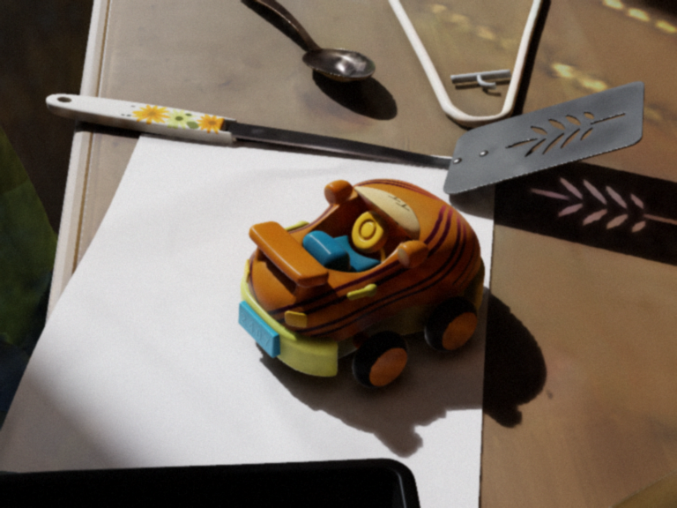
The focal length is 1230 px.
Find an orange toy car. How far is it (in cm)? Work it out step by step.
Pixel: (293, 310)
Opposite edges: (246, 261), (481, 299)
Size in the image = √((481 - 246)² + (299 - 261)²) = 238 px
Real size ≈ 11.8 cm
Depth = focal length × real size / size in the image = 1230 × 11.8 / 238 = 61.0 cm
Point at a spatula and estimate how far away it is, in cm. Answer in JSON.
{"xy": [488, 145], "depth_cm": 71.9}
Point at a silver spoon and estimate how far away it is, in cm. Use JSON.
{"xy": [338, 70], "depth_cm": 80.6}
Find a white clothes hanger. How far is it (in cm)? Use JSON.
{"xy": [510, 104], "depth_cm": 76.7}
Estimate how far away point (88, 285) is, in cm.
63.2
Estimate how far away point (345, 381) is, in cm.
57.9
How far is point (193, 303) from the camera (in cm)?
62.2
